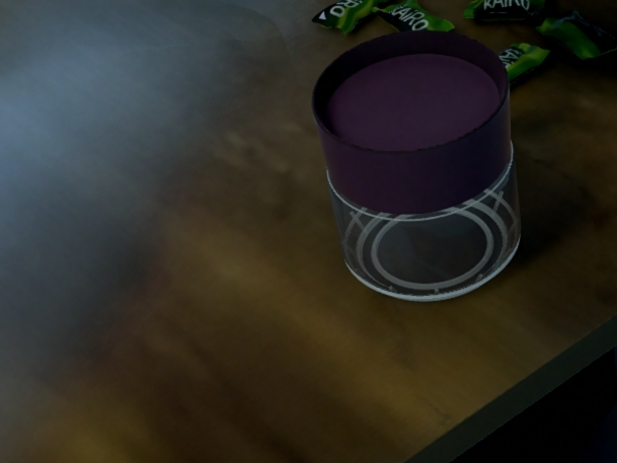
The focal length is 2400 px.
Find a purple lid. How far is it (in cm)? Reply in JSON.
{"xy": [381, 132], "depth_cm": 112.9}
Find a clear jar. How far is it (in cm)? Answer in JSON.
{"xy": [433, 245], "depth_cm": 113.5}
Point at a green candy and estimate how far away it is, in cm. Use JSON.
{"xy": [591, 44], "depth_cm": 128.5}
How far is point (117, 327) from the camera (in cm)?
119.5
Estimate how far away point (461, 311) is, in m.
1.161
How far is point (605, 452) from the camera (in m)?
2.080
